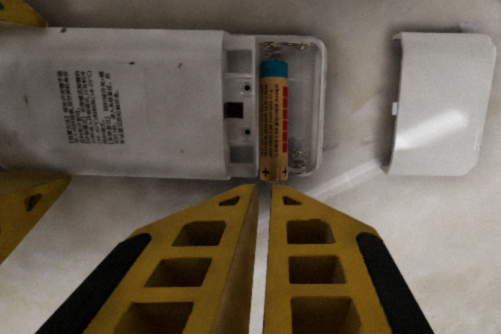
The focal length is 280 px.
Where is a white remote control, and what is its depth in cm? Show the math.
Position in the image: (117, 106)
Edge pixels: (145, 176), (147, 29)
Apparent size = sqrt((147 - 145)^2 + (176 - 29)^2) = 147 px
Actual size ≈ 5.3 cm
Depth = focal length * actual size / apparent size = 280 * 5.3 / 147 = 10.1 cm
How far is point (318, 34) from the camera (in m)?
0.108
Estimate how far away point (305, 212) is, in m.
0.071
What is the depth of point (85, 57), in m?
0.092
